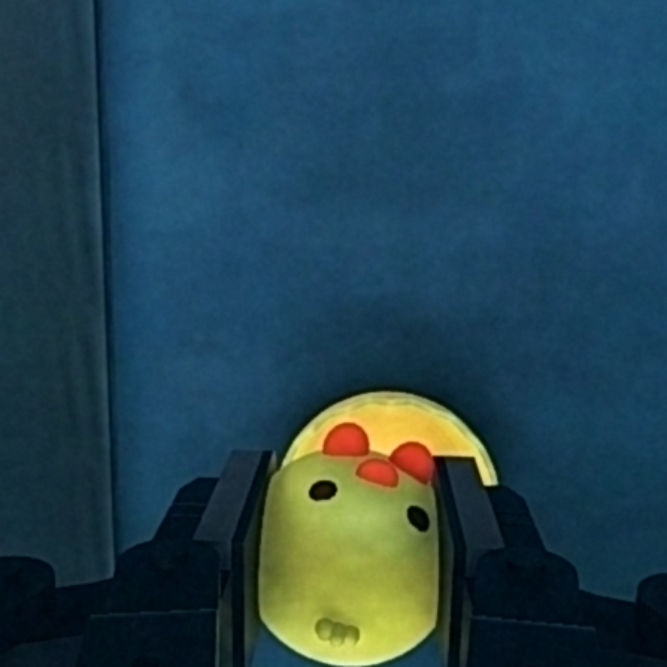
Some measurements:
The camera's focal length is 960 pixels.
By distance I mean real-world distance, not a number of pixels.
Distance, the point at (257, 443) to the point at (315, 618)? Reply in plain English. It's about 8.4cm.
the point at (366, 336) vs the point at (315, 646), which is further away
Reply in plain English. The point at (366, 336) is deeper.
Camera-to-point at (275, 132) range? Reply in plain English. Somewhere near 19.7cm.
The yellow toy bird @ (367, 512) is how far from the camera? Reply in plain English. 13.7cm or so.
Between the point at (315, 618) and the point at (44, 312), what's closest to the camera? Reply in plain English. The point at (315, 618).
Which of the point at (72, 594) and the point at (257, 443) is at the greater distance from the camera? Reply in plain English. The point at (257, 443) sits farther back.
